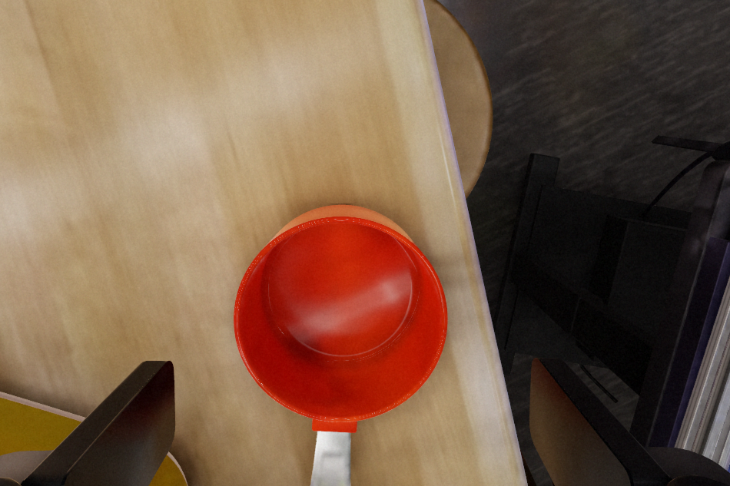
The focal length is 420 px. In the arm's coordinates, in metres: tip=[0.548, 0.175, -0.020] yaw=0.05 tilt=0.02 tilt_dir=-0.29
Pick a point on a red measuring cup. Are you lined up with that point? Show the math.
Red measuring cup: at (340, 332)
Spot straight below the gripper: (349, 289)
Error right in the picture ≈ -0.005 m
Error up in the picture ≈ -0.019 m
Picture right, in the arm's axes = (cos(yaw), sin(yaw)) = (cos(0.05), sin(0.05)) = (0.999, 0.050)
Picture up, in the arm's axes = (-sin(yaw), cos(yaw)) = (-0.050, 0.999)
Move = error right × picture right + error up × picture up = -0.005 × (0.999, 0.050) + (-0.019) × (-0.050, 0.999) = (-0.004, -0.019) m
New position = tip + move = (0.548, 0.175) + (-0.004, -0.019) = (0.544, 0.156) m
Length of the move = √((-0.004)² + (-0.019)²) = 0.019 m
Lined up (within 0.02 m)? 0.019 < 0.02, so yes
